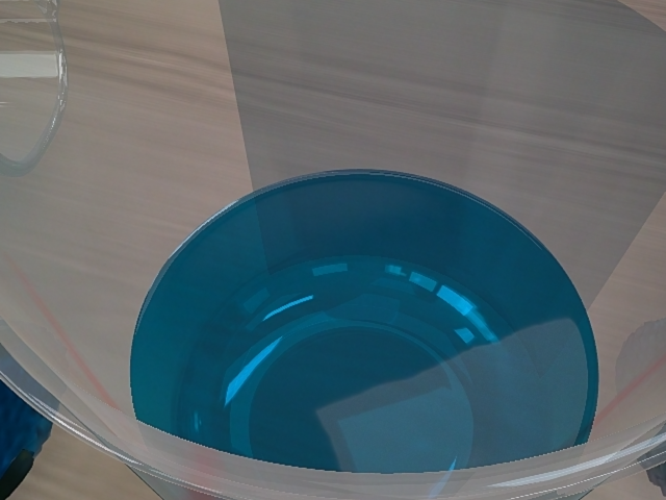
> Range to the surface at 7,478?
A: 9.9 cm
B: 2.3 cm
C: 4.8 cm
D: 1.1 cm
A: 9.9 cm
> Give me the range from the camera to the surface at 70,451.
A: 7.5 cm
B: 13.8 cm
B: 13.8 cm
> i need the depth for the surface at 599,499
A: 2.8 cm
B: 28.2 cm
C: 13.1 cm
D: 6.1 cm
C: 13.1 cm
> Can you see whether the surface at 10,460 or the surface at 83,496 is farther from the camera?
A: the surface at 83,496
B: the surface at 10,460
A: the surface at 83,496
